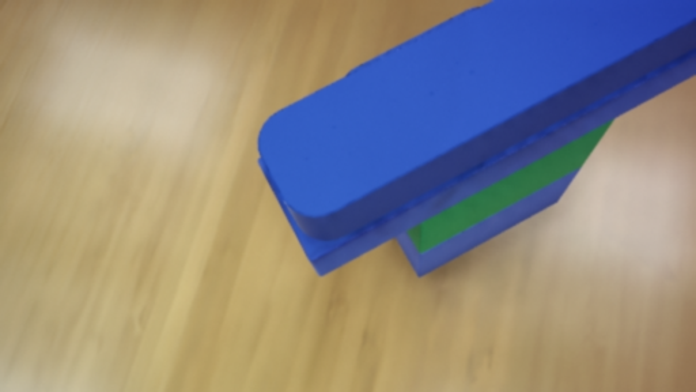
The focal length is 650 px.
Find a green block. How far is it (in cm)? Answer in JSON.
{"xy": [543, 169], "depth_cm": 19.3}
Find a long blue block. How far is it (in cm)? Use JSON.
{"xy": [496, 115], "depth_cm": 14.2}
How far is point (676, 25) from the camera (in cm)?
14.6
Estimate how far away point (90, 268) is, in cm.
26.1
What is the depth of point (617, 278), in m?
0.242
